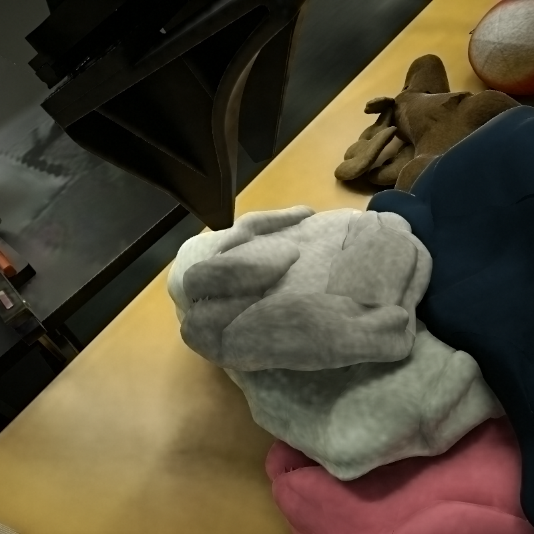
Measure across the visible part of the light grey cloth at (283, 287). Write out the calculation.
True size ≈ 12.0 cm
Edges: (183, 289), (427, 286)
Apparent size = sqrt((427 - 183)^2 + (289 - 286)^2) = 244 px
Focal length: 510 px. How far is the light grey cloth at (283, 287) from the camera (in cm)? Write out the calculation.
Depth = focal length * true size / apparent size = 510 * 12.0 / 244 = 25.1 cm
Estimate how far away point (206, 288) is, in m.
0.264
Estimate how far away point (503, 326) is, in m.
0.212
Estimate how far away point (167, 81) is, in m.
0.163
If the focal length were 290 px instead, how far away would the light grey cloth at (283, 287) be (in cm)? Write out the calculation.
Depth = focal length * true size / apparent size = 290 * 12.0 / 244 = 14.3 cm
